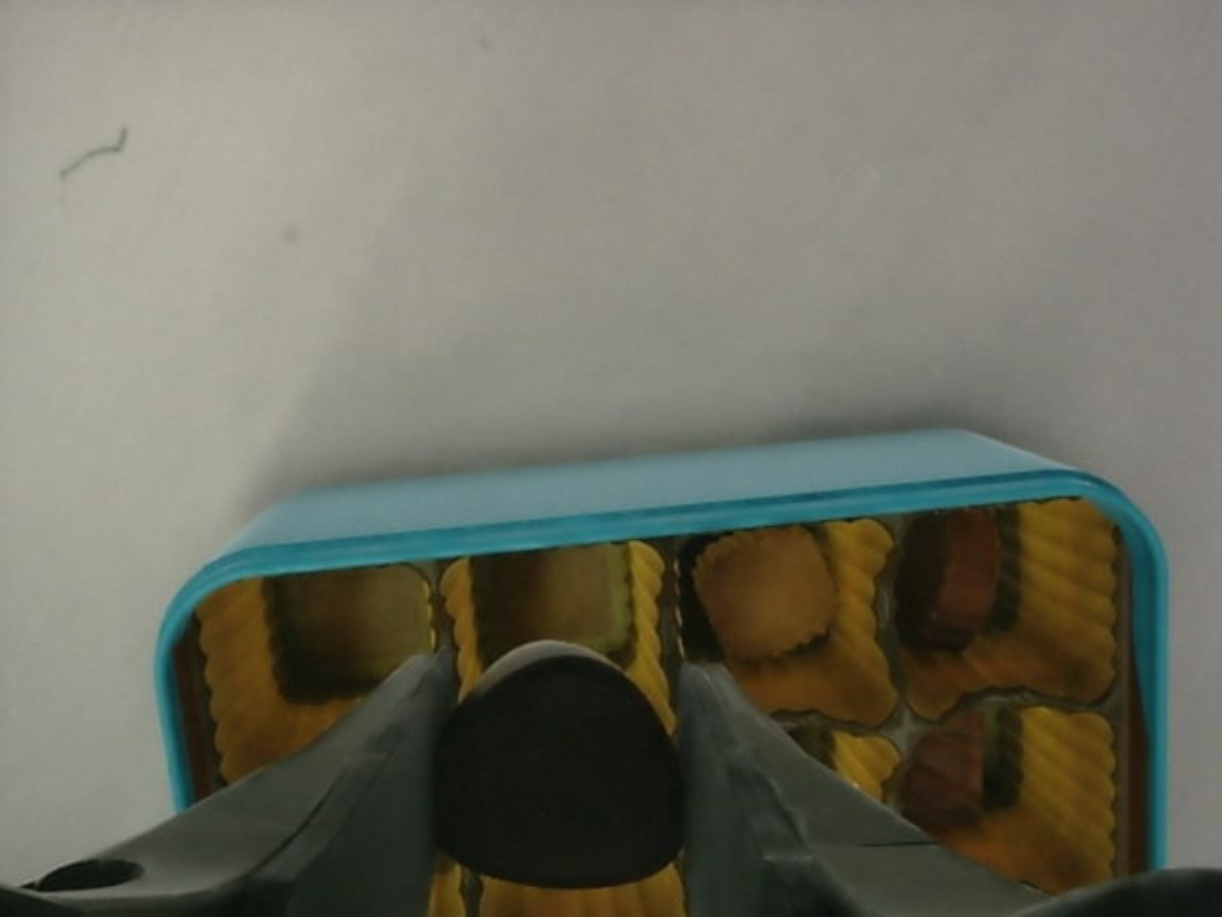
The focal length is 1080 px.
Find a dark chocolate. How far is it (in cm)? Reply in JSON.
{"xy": [512, 810], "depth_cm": 13.6}
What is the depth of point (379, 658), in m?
0.24
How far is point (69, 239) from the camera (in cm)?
22.9
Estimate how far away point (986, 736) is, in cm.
26.1
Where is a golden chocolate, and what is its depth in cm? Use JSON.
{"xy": [760, 614], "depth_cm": 23.3}
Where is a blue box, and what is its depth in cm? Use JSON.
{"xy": [552, 495], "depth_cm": 21.1}
